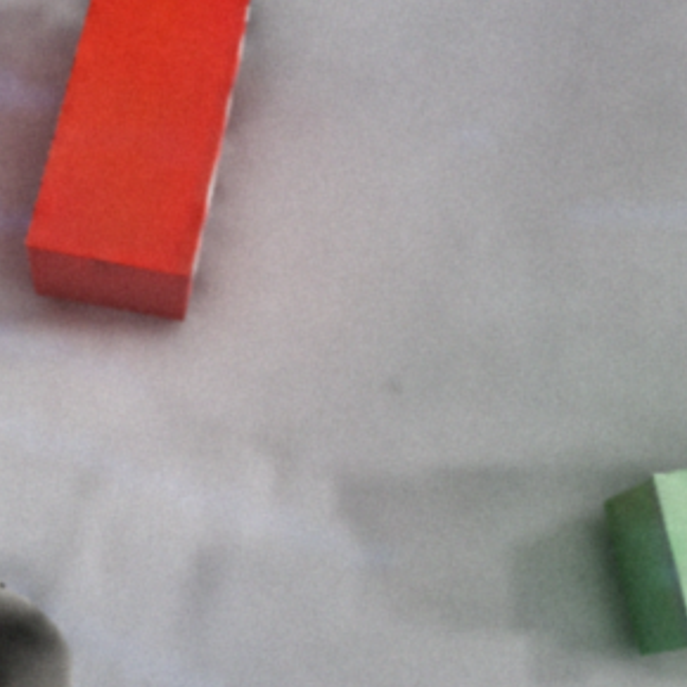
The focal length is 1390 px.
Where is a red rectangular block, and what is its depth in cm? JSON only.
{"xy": [148, 155], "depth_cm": 25.1}
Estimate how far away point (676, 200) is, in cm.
30.2
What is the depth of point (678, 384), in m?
0.285
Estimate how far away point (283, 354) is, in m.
0.272
